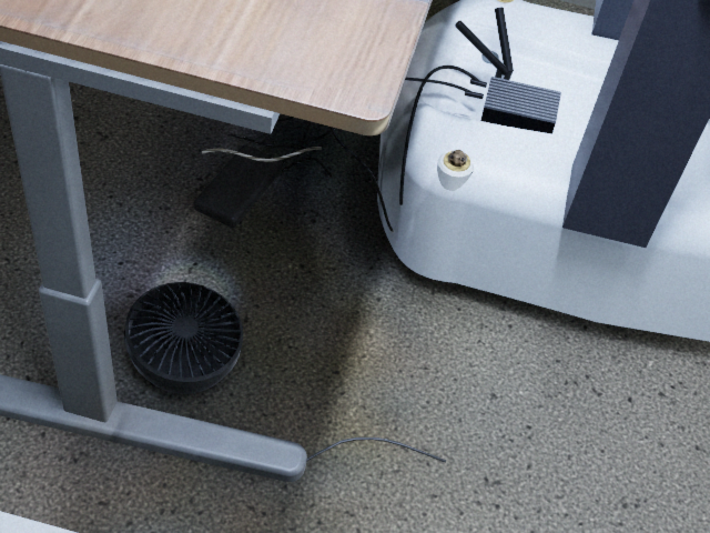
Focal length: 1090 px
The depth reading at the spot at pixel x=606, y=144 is 1.64m.
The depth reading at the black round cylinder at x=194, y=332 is 1.91m.
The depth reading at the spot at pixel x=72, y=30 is 1.22m.
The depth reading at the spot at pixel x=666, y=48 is 1.49m.
